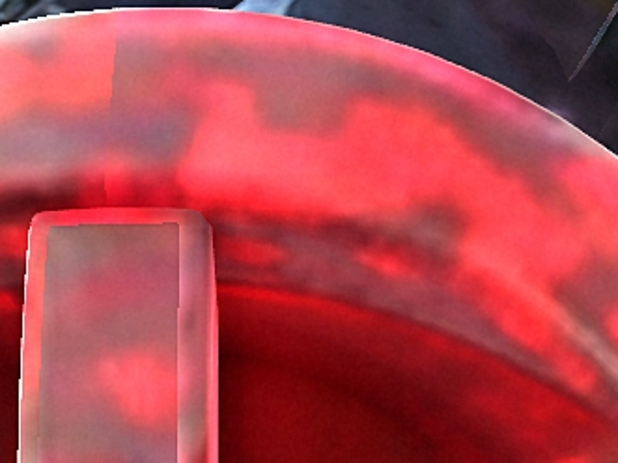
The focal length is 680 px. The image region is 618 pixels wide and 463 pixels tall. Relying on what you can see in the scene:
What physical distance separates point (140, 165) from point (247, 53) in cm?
1.4

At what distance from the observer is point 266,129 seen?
5.8 cm

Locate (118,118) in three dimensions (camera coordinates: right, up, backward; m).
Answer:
(-0.016, 0.010, -0.058)

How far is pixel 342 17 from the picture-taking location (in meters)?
0.258

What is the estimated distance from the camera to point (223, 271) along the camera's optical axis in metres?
0.066

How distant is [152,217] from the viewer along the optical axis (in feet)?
0.185

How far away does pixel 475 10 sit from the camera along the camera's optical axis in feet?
0.913

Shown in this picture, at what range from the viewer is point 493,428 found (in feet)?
0.233

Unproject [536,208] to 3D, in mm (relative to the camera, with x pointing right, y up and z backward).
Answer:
(20, 2, -59)

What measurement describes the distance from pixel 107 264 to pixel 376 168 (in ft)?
0.079

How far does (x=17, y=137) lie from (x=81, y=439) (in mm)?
27

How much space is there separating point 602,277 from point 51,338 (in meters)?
0.048

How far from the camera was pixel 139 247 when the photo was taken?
0.055 m

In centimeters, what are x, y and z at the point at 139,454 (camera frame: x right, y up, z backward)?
(-1.3, -1.7, -5.0)

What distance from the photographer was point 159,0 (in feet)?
0.916

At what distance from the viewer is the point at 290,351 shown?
2.97 inches
